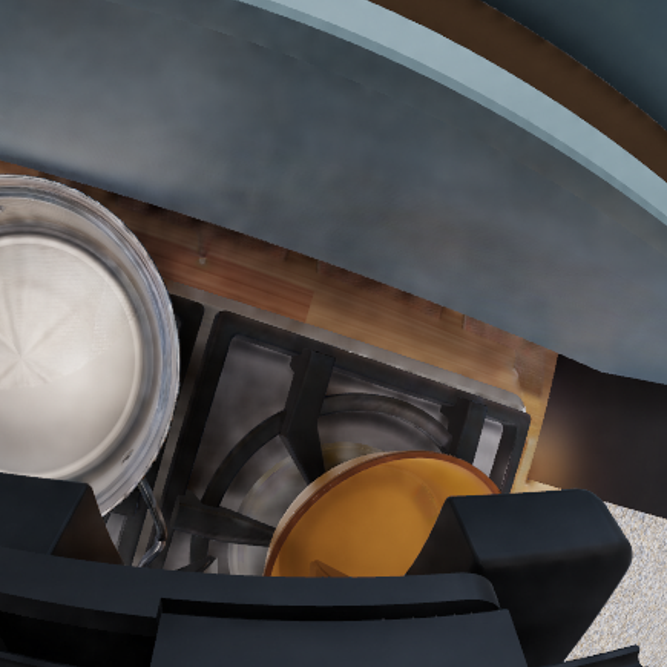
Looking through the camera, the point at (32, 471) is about 5 inches away.
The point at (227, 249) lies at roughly 8 inches from the camera.
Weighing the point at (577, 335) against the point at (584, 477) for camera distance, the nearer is the point at (577, 335).
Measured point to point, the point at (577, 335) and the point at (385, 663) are 5 inches apart.
